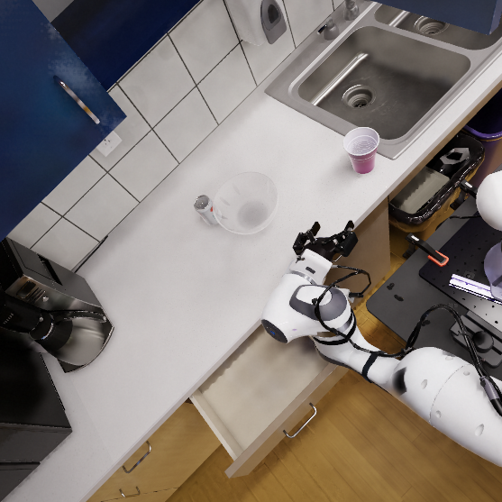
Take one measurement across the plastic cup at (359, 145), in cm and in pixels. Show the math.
Actual span ~ 12.8 cm
Endpoints: (355, 171), (363, 127)
Apparent span = sqrt((363 - 355)**2 + (171 - 127)**2) = 45 px
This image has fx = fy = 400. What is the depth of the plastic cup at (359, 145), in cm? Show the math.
Distance from the camera = focal length * actual span / apparent span = 400 * 12.8 / 45 = 113.8 cm
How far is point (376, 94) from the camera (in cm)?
142.1
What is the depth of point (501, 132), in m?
1.419
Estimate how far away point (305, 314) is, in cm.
79.3
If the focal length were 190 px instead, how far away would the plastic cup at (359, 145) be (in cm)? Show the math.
Distance from the camera = focal length * actual span / apparent span = 190 * 12.8 / 45 = 54.0 cm
